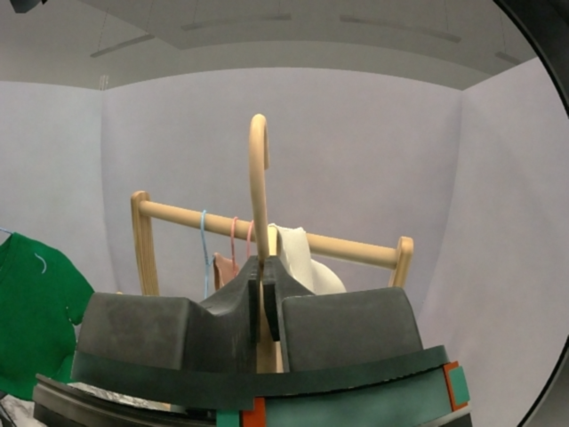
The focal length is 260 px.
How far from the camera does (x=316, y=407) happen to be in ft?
0.084

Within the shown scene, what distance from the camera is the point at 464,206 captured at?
51.0cm

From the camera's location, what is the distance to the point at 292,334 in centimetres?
3.3

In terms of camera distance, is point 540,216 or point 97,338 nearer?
point 97,338

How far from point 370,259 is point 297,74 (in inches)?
20.39

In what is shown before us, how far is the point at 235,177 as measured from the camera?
71.1 cm

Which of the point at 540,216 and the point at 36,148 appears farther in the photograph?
the point at 36,148

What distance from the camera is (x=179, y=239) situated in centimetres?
80.6

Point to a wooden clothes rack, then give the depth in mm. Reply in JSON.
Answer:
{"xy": [180, 214], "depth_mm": 439}

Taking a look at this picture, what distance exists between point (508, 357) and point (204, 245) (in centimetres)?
55.1

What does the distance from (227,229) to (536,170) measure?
1.690 feet

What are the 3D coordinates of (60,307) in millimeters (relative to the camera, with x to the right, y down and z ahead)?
(-514, 215, 398)

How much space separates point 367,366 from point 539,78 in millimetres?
497

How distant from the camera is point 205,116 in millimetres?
690

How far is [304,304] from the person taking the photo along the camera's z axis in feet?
0.120

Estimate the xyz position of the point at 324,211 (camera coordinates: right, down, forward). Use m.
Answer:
(0.105, -0.006, 0.675)

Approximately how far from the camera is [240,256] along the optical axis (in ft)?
2.508

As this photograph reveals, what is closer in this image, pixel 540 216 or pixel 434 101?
pixel 540 216
